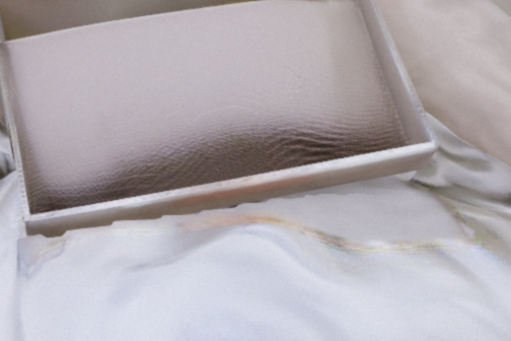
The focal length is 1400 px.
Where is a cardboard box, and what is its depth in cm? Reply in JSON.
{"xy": [242, 44], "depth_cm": 109.4}
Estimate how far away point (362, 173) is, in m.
1.015
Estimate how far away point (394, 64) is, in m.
1.053
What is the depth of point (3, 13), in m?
1.273
